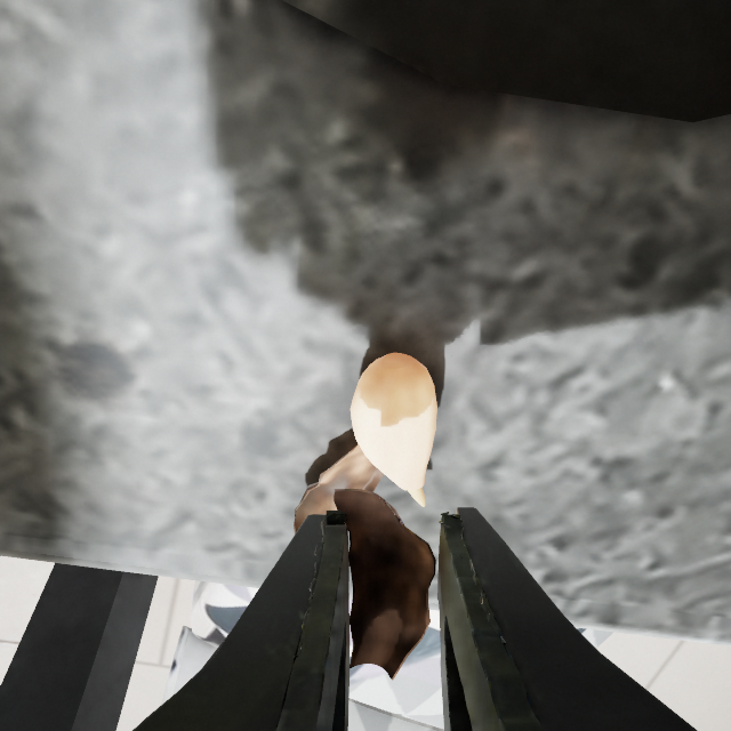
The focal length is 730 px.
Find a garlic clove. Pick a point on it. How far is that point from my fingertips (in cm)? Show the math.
Where the fingertips would meet: at (393, 548), depth ≈ 9.8 cm
Garlic clove: at (401, 393), depth ≈ 11.5 cm
Forward = object depth - fingertip depth = 11.5 - 9.8 = 1.7 cm
Right of the fingertips ≈ 0.2 cm
Down from the fingertips ≈ -2.0 cm
Distance = sqrt(forward^2 + right^2 + down^2) = sqrt(1.7^2 + 0.2^2 + (-2.0)^2) = 2.6 cm
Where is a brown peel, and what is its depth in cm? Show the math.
Pixel: (394, 580)
Edges: (381, 498), (398, 672)
Apparent size = sqrt((398 - 381)^2 + (672 - 498)^2) = 175 px
Real size ≈ 2.3 cm
Distance = focal length * real size / apparent size = 730 * 2.3 / 175 = 9.6 cm
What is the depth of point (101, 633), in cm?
47.3
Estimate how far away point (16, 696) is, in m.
0.440
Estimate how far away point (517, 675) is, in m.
0.056
